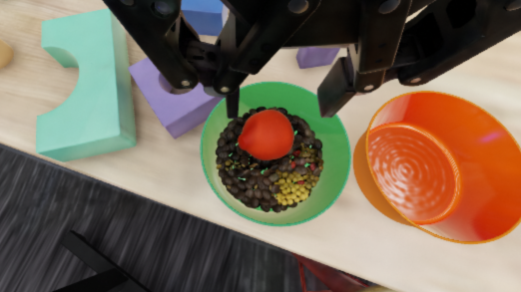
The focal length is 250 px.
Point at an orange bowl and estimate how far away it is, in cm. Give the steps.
Position in the image: (483, 195)
Edges: (421, 230), (471, 101)
Apparent size = √((471 − 421)² + (230 − 101)²) = 138 px
True size ≈ 11.7 cm
Distance from the camera = focal length × true size / apparent size = 250 × 11.7 / 138 = 21.2 cm
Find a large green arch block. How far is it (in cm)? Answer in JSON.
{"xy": [108, 122], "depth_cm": 22.4}
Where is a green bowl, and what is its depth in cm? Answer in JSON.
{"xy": [290, 93], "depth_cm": 22.5}
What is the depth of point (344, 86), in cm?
13.0
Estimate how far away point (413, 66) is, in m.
0.109
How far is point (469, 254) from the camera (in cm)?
21.3
